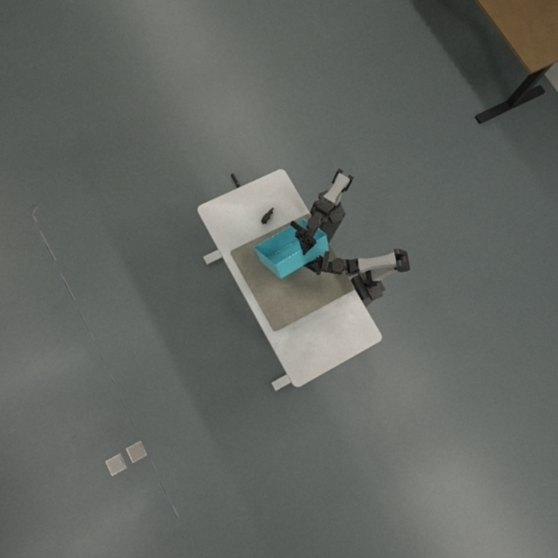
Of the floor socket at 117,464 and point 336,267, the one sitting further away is the floor socket at 117,464.
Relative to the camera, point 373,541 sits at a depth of 3.25 m.
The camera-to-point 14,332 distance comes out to 3.36 m.
